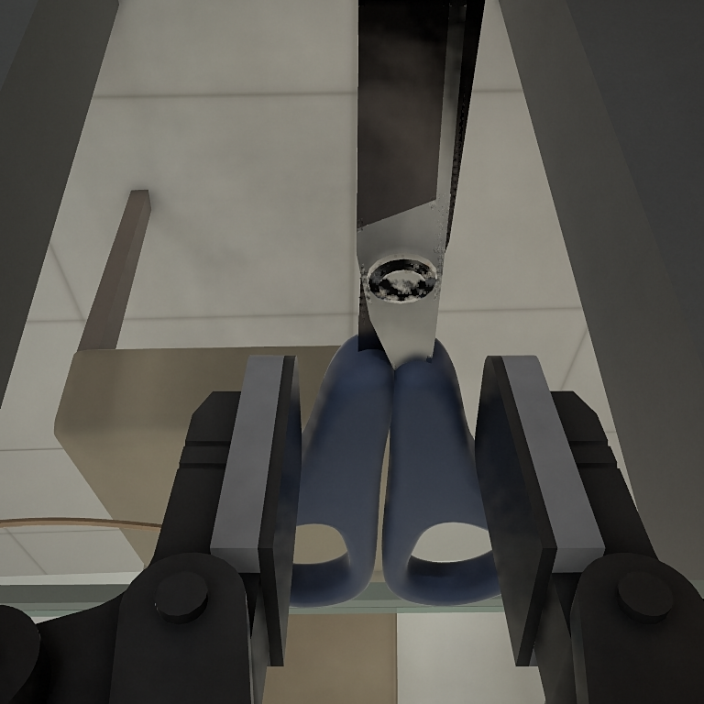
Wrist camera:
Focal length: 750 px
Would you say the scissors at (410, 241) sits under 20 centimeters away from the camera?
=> Yes.
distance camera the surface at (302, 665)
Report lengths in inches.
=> I'd estimate 44.0 inches.
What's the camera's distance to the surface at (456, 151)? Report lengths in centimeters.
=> I'd say 7.7 centimeters.
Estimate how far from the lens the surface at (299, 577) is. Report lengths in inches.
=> Somewhere near 7.1 inches.
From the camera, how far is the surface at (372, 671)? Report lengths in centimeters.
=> Somewhere near 110.8 centimeters.
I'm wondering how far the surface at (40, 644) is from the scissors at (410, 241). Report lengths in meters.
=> About 0.055 meters, straight-line.
